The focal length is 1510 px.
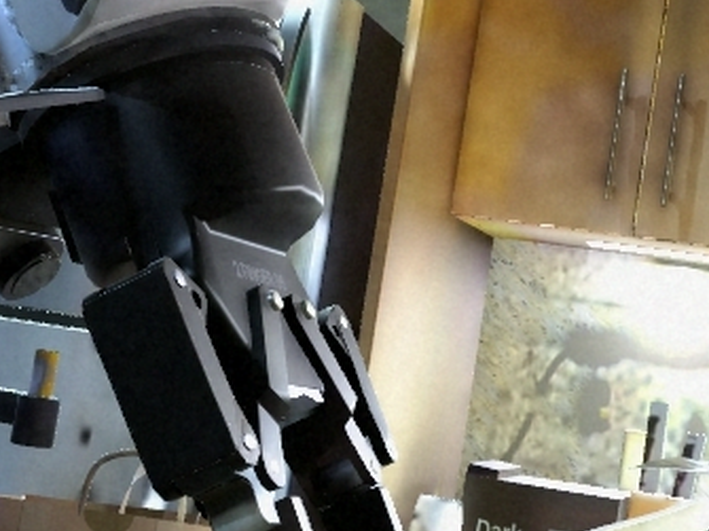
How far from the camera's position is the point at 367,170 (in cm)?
226.5

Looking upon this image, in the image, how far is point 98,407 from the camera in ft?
6.982

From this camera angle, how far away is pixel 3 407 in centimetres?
111.4

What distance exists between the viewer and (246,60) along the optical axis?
1.516 ft

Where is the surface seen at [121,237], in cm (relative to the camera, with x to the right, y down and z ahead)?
(-6.5, -0.8, 44.2)

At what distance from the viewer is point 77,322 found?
2.188 meters

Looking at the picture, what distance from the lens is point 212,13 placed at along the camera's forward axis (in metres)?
0.452

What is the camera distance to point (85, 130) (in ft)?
1.474

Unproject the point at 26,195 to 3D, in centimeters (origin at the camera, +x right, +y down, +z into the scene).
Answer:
(-10.3, -2.2, 50.2)

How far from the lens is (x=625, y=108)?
231.8cm

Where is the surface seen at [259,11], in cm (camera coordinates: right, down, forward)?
(-2.8, -7.6, 46.7)

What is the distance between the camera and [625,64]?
7.627 ft

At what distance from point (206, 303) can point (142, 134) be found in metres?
0.058
